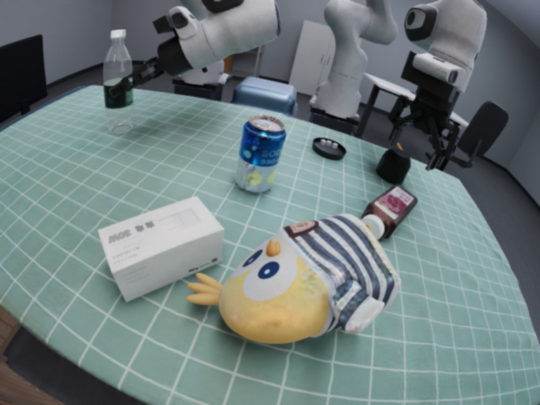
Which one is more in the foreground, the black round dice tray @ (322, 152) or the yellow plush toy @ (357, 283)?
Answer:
the yellow plush toy
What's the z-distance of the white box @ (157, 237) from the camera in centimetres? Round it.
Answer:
23 cm
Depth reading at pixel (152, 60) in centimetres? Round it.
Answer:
38 cm
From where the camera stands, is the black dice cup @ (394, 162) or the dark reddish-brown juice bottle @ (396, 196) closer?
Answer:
the dark reddish-brown juice bottle
